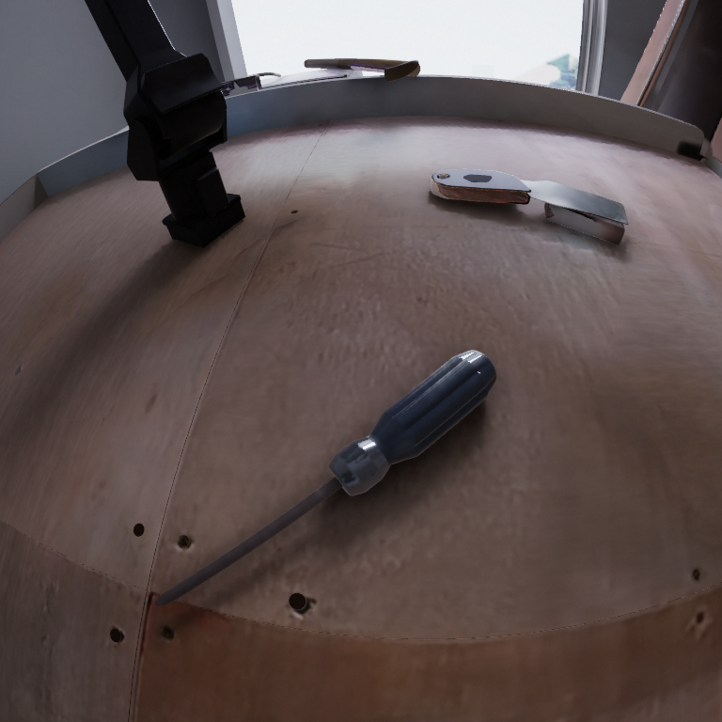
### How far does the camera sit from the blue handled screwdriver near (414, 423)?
The blue handled screwdriver near (414, 423) has a depth from the camera of 16.5 centimeters.

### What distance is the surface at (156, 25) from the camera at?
Relative to the camera, the surface at (156, 25) sits at a depth of 18.5 centimeters.

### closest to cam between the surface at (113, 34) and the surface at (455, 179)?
Between the surface at (113, 34) and the surface at (455, 179), the one closer to the camera is the surface at (113, 34).

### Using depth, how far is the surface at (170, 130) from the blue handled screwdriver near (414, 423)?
The blue handled screwdriver near (414, 423) lies at a distance from the surface at (170, 130) of about 27.4 centimeters.

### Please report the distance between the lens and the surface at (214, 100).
The range from the camera to the surface at (214, 100) is 24.0 centimeters.

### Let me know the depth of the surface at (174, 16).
The camera is separated from the surface at (174, 16) by 76.5 centimeters.

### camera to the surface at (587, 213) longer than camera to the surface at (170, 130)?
Yes

